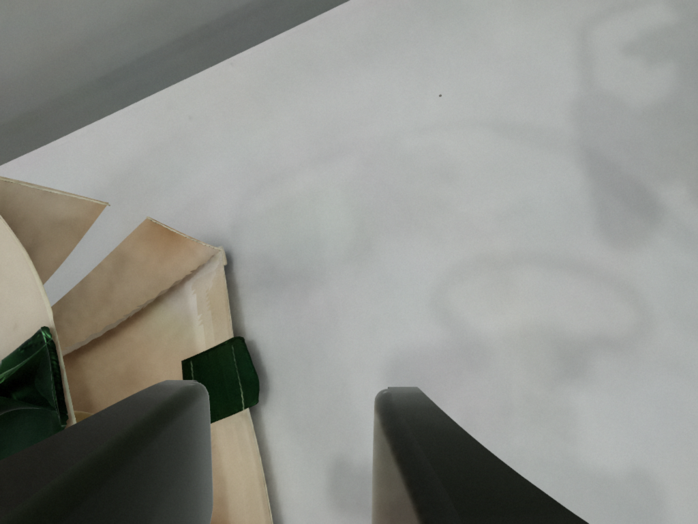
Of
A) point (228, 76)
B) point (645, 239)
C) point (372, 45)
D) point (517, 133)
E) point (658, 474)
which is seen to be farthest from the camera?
point (228, 76)

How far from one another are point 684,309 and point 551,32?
0.182 m

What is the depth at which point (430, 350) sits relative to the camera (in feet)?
0.888

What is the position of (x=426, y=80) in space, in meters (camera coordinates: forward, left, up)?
(0.326, -0.050, 0.118)

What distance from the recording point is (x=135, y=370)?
300mm

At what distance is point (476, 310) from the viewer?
0.271 meters

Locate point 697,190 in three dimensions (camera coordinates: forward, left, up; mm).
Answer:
(260, -180, 37)

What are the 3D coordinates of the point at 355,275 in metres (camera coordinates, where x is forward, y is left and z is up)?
(0.296, -0.004, -0.008)

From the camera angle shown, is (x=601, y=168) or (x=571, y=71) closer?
(x=601, y=168)

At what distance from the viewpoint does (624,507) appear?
226 mm

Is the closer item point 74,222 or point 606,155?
point 74,222

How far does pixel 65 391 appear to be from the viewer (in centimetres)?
18.7

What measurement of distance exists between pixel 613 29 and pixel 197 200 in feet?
0.928

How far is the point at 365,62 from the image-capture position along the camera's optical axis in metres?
0.344

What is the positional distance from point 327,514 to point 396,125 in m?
0.229

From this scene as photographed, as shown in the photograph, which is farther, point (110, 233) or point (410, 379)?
point (110, 233)

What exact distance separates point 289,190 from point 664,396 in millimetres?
235

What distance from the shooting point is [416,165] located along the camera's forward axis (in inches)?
12.15

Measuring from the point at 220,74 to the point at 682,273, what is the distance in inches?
12.83

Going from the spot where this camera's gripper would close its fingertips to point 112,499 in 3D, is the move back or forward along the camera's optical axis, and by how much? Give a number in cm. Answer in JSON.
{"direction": "back", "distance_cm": 2.8}

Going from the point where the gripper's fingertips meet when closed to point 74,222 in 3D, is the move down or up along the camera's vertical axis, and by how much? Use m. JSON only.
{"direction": "up", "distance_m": 0.044}

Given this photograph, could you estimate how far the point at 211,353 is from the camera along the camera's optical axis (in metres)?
0.285

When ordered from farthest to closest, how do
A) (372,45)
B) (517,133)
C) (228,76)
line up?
(228,76) → (372,45) → (517,133)

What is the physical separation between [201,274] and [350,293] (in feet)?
0.313

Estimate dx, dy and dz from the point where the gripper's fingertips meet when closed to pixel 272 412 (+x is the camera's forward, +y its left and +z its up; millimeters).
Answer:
(212, 35, -59)

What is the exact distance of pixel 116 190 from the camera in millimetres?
369

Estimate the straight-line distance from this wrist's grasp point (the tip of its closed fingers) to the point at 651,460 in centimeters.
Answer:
22.3
